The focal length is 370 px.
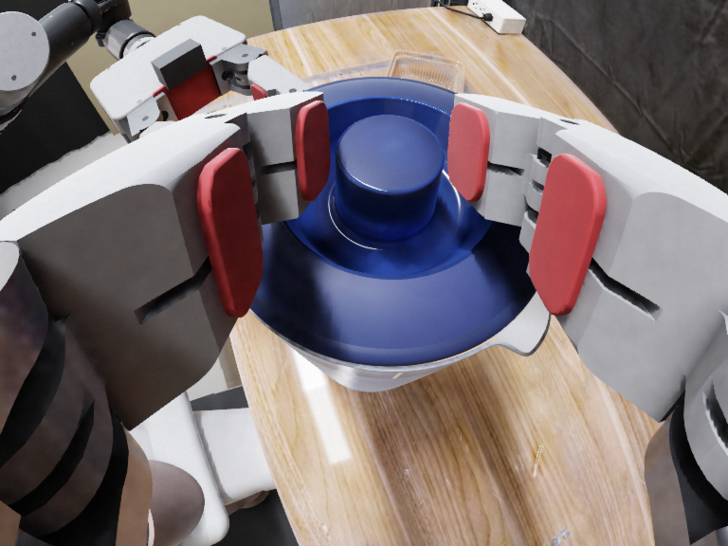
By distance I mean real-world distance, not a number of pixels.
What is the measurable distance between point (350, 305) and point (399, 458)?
28.7 cm

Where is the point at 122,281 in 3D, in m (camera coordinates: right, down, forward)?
(-0.033, 0.001, 0.043)

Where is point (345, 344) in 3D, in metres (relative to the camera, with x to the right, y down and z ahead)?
(-0.007, 0.025, 0.129)

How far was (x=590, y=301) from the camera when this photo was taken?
0.057 metres

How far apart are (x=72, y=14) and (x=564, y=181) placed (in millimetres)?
490

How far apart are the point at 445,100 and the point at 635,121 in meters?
0.591

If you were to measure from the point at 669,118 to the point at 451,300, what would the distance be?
2.058 ft

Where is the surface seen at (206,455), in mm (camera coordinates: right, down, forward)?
(-286, 331, 568)

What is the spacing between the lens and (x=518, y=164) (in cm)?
9.7

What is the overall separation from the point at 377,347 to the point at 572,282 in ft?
0.261

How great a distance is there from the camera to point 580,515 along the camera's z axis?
1.019 feet

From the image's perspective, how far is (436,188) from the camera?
143mm

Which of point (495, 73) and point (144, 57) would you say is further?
point (495, 73)

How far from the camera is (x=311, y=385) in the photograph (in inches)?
14.92

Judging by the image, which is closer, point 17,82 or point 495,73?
point 17,82

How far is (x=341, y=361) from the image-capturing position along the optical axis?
5.21 inches

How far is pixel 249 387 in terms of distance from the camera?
37.6cm

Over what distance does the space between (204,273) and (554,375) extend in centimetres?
42.5

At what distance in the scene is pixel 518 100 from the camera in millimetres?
569

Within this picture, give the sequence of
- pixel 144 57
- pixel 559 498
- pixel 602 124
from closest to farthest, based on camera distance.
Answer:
1. pixel 144 57
2. pixel 559 498
3. pixel 602 124

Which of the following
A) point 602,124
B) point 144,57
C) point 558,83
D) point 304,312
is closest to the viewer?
point 304,312

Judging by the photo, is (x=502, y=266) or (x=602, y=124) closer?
(x=502, y=266)

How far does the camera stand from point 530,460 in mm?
343
